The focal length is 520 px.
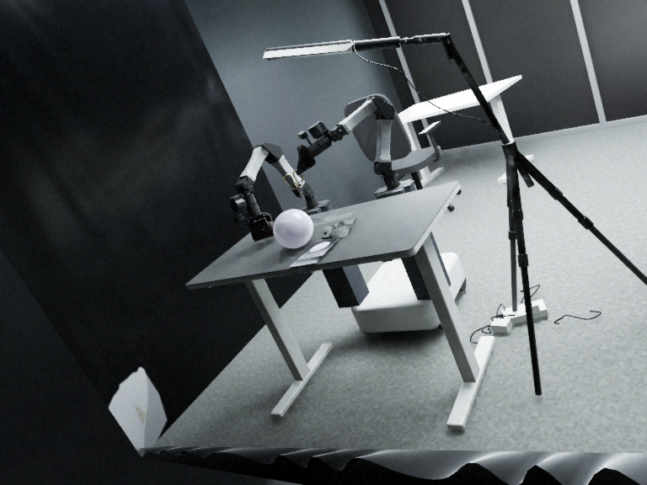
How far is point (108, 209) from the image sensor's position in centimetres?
287.3

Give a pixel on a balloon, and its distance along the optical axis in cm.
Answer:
[296,225], 215.1 cm

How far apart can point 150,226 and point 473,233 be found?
7.174ft

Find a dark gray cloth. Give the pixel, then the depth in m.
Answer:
(339, 230), 2.139 m

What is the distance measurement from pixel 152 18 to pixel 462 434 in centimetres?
303.6

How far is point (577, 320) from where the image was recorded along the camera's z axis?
236.6cm

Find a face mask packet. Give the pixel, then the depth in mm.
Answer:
[318, 248], 2064 mm

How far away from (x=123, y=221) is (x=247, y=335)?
116.1 cm

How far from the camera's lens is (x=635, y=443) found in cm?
169.1

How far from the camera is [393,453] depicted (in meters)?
1.983

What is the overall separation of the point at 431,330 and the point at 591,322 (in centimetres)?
78.4

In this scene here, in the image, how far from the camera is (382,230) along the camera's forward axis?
199.9 cm

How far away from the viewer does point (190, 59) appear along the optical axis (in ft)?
11.583

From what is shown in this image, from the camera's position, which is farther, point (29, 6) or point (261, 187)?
point (261, 187)

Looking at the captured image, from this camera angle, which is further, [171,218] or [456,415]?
[171,218]

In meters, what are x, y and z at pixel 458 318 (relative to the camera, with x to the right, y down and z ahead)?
(0.568, 0.320, 2.165)

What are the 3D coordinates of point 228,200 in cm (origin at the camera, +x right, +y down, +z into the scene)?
(-66.4, -29.2, 361.6)

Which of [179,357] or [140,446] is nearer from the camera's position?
[140,446]

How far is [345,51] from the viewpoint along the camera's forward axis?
2012 mm

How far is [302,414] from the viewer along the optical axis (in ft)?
8.422
